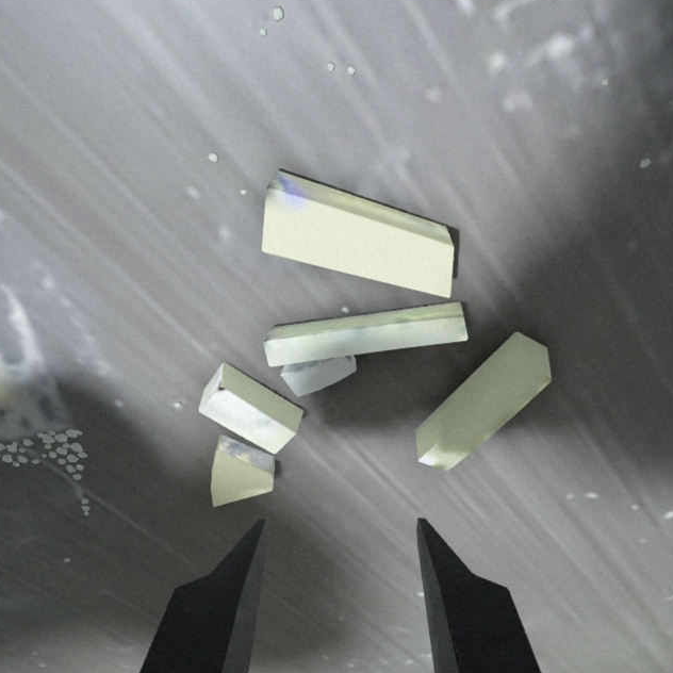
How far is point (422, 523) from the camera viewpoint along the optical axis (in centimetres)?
13.4

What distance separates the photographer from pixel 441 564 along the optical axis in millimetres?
114

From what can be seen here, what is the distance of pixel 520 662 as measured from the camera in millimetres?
89

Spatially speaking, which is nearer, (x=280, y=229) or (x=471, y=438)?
(x=280, y=229)

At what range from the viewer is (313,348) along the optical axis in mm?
158

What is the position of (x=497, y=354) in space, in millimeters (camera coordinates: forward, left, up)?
(168, -47, -5)

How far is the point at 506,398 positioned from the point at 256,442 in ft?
0.246

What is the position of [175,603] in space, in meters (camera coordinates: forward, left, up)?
(0.102, 0.028, -0.047)

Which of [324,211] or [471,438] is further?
[471,438]

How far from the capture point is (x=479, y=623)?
0.097 meters

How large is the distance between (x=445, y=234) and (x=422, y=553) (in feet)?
0.245

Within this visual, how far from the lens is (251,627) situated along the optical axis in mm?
116

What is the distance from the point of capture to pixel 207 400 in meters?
0.167

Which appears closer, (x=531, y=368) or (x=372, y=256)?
(x=372, y=256)

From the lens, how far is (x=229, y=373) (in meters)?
0.171

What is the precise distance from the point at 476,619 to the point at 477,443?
0.080 m

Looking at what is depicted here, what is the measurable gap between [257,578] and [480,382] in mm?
83
